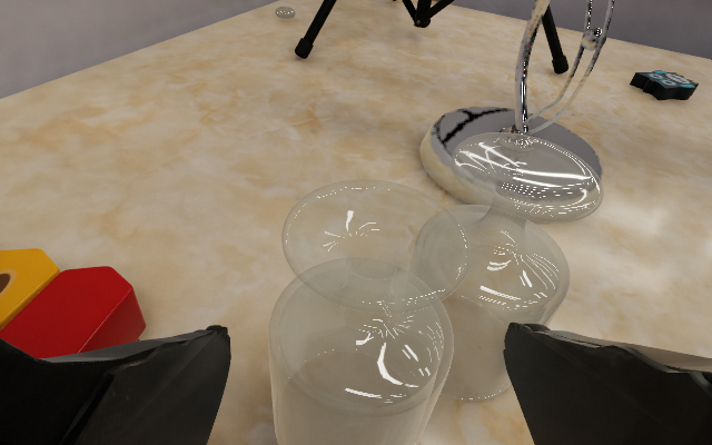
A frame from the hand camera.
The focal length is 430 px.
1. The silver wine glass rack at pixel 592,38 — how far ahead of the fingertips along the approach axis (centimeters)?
That'd be 19.7 centimeters.
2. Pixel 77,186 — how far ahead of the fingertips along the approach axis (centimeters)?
That'd be 17.8 centimeters.
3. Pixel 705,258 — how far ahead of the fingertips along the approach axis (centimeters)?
That'd be 15.0 centimeters.
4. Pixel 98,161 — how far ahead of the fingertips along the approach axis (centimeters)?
That'd be 21.0 centimeters.
